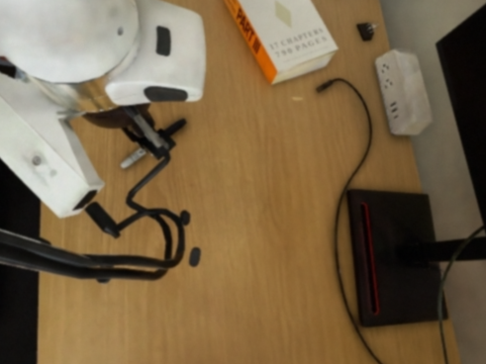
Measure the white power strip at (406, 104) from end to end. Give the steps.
Actual span ≈ 19.7 cm
Edge pixels: (394, 48), (414, 135)
Apparent span = √((414 − 394)² + (135 − 48)²) = 89 px
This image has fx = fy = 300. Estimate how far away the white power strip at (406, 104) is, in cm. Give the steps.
Distance from the camera = focal length × actual span / apparent span = 300 × 19.7 / 89 = 66.4 cm
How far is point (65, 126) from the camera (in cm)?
23.1
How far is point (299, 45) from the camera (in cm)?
59.3
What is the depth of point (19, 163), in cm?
22.3
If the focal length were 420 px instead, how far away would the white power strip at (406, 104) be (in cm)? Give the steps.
Distance from the camera = focal length × actual span / apparent span = 420 × 19.7 / 89 = 93.0 cm
